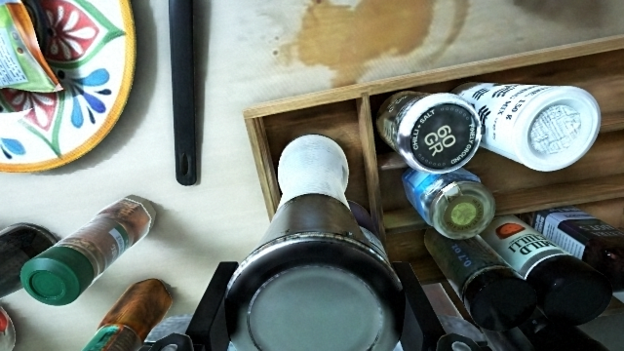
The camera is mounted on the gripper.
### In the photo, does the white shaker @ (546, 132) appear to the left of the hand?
no

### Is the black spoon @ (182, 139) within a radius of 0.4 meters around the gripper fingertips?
yes

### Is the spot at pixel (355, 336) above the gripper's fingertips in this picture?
No.

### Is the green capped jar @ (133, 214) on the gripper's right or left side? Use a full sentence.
To bring the tool in line with the green capped jar @ (133, 214), nudge it left.

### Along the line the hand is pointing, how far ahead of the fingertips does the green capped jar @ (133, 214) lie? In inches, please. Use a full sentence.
Moving straight along its axis, the tool tip reaches the level of the green capped jar @ (133, 214) after 5.9 inches.

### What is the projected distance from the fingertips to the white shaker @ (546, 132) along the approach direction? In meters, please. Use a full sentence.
Only counting the approach direction, the white shaker @ (546, 132) is forward of the fingertip plane by 0.068 meters.

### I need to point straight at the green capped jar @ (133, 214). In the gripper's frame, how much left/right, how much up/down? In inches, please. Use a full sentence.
The sideways and vertical offset from the gripper's axis to the green capped jar @ (133, 214) is 6.7 inches to the left and 1.8 inches down.

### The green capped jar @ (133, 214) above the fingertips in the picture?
Yes.

